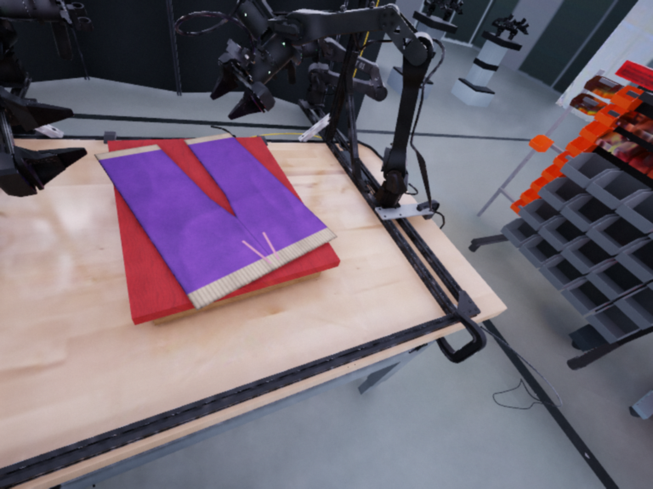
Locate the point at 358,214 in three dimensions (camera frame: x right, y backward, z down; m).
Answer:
(0.091, -0.820, -0.086)

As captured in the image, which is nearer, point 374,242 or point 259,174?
point 259,174

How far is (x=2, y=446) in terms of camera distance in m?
0.350

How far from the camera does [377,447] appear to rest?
1.177m

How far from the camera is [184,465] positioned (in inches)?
39.24

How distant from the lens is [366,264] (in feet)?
2.293

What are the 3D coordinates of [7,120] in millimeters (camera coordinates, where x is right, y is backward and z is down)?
(-460, -414, -179)

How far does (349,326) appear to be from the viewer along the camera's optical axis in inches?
22.62

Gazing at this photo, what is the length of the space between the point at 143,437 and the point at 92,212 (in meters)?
0.464

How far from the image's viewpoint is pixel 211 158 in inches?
27.30

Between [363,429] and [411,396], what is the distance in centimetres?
29.2

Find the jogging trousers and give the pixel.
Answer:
[257, 199]

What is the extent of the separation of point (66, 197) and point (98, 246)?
0.164m

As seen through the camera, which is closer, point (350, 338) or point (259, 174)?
point (350, 338)

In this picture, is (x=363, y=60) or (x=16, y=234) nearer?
(x=16, y=234)

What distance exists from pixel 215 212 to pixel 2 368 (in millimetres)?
373

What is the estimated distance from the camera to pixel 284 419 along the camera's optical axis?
3.811 ft

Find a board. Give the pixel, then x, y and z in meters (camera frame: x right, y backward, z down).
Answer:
[164,300], at (-0.247, -0.440, 0.086)

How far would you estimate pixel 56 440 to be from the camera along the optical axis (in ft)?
1.195
